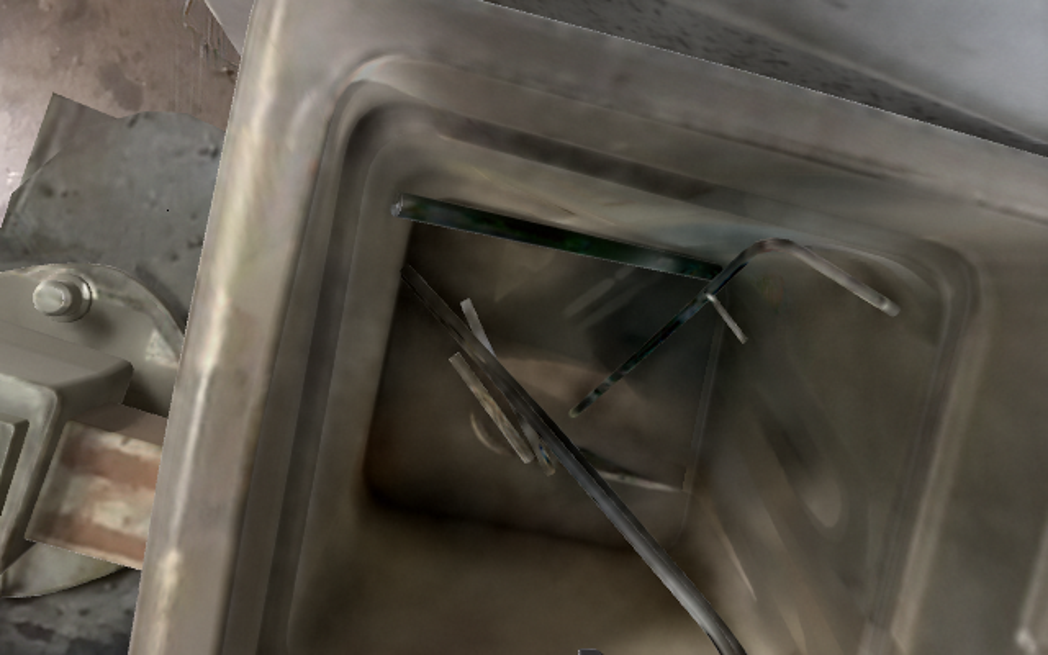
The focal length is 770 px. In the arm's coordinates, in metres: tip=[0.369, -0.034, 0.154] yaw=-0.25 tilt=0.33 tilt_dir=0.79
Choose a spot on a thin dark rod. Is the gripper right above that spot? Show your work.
Thin dark rod: pixel (609, 382)
Where the gripper would land: (450, 427)
Error right in the picture ≈ 0.053 m
Error up in the picture ≈ 0.023 m
Picture right, in the arm's axes = (cos(yaw), sin(yaw)) = (cos(-0.25), sin(-0.25)) = (0.969, -0.247)
Picture up, in the arm's axes = (-sin(yaw), cos(yaw)) = (0.247, 0.969)
Move = error right × picture right + error up × picture up = 0.053 × (0.969, -0.247) + 0.023 × (0.247, 0.969) = (0.057, 0.009) m
Target = tip + move = (0.369, -0.034) + (0.057, 0.009) = (0.426, -0.025) m
Distance to move = √(0.057² + 0.009²) = 0.058 m
Lined up (within 0.02 m)? 0.058 ≥ 0.02, so no
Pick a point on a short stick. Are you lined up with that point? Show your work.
Short stick: pixel (457, 359)
Where the gripper would land: (450, 427)
Error right in the picture ≈ 0.002 m
Error up in the picture ≈ 0.026 m
Picture right, in the arm's axes = (cos(yaw), sin(yaw)) = (cos(-0.25), sin(-0.25)) = (0.969, -0.247)
Picture up, in the arm's axes = (-sin(yaw), cos(yaw)) = (0.247, 0.969)
Move = error right × picture right + error up × picture up = 0.002 × (0.969, -0.247) + 0.026 × (0.247, 0.969) = (0.008, 0.025) m
Target = tip + move = (0.369, -0.034) + (0.008, 0.025) = (0.377, -0.009) m
Distance to move = √(0.008² + 0.025²) = 0.026 m
Lined up (within 0.02 m)? 0.026 ≥ 0.02, so no
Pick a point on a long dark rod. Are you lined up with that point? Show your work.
Long dark rod: pixel (467, 215)
Where the gripper would land: (450, 427)
Error right in the picture ≈ -0.002 m
Error up in the picture ≈ 0.075 m
Picture right, in the arm's axes = (cos(yaw), sin(yaw)) = (cos(-0.25), sin(-0.25)) = (0.969, -0.247)
Picture up, in the arm's axes = (-sin(yaw), cos(yaw)) = (0.247, 0.969)
Move = error right × picture right + error up × picture up = -0.002 × (0.969, -0.247) + 0.075 × (0.247, 0.969) = (0.017, 0.073) m
Target = tip + move = (0.369, -0.034) + (0.017, 0.073) = (0.386, 0.039) m
Distance to move = √(0.017² + 0.073²) = 0.075 m
Lined up (within 0.02 m)? 0.075 ≥ 0.02, so no
